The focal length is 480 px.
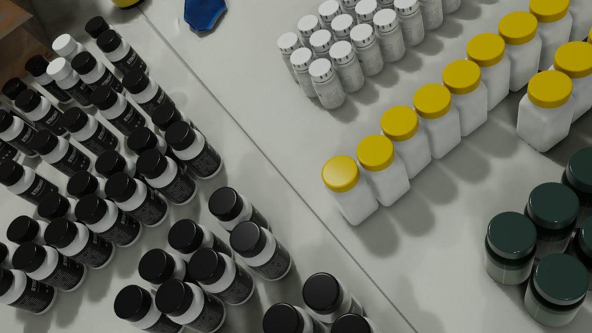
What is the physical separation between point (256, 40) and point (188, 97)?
16.4cm

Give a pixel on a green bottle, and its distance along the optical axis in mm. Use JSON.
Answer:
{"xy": [511, 242], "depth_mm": 459}

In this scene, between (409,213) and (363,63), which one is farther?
(363,63)

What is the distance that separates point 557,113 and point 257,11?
1.904 feet

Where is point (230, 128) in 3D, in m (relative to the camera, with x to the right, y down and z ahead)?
(-0.108, -0.064, 0.793)

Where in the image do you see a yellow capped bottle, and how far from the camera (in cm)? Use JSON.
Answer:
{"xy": [354, 202], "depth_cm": 58.6}

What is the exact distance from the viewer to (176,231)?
598mm

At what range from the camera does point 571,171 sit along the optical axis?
47.4cm

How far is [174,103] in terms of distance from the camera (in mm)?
858

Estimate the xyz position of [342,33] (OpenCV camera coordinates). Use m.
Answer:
(0.070, -0.199, 0.716)

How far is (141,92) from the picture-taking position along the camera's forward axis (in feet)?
2.58

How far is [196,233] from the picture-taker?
1.931 ft

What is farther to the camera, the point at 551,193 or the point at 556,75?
the point at 556,75

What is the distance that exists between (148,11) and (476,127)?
0.75 meters

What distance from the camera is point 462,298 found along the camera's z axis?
547 mm

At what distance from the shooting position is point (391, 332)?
0.55 metres

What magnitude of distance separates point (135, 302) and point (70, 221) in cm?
19.1

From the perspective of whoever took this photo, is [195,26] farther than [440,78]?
Yes

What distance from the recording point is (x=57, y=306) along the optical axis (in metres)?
0.73
